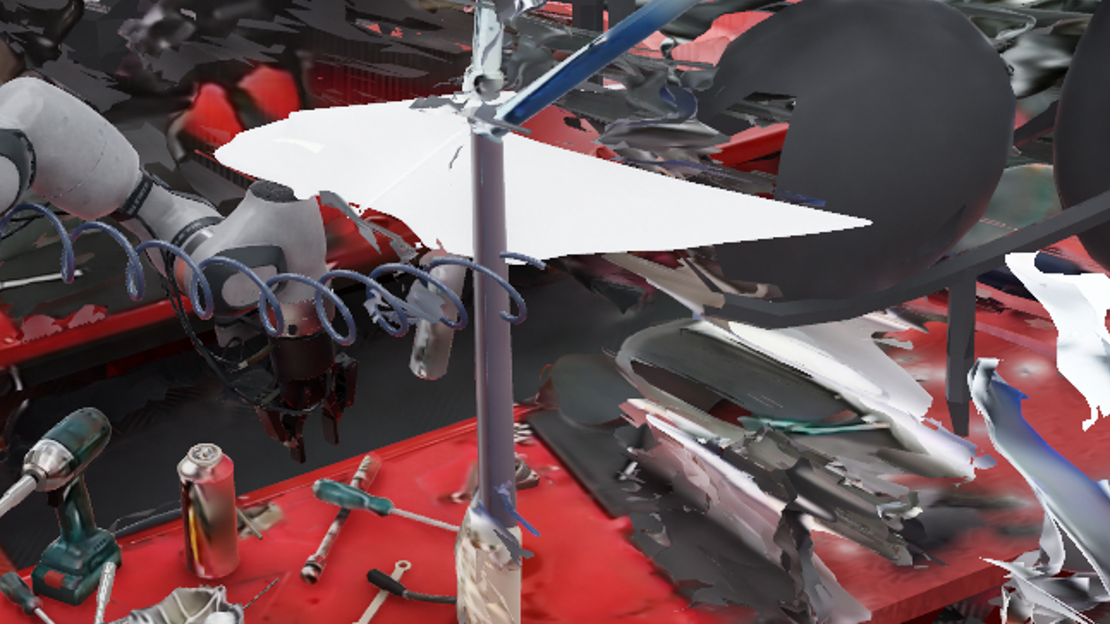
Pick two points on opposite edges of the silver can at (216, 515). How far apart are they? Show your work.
Actual size ~ 6.4 cm
Endpoints: (182, 518), (236, 514)
Size in the image = sqrt((236 - 182)**2 + (518 - 514)**2) = 54 px
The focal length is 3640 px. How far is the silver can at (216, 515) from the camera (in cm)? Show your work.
Depth = focal length * actual size / size in the image = 3640 * 6.4 / 54 = 431.4 cm
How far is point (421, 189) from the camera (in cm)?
407.1
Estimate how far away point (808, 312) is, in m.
4.355
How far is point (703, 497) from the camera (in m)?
4.386
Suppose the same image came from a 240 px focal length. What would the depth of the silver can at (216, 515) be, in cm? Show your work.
Depth = focal length * actual size / size in the image = 240 * 6.4 / 54 = 28.4 cm
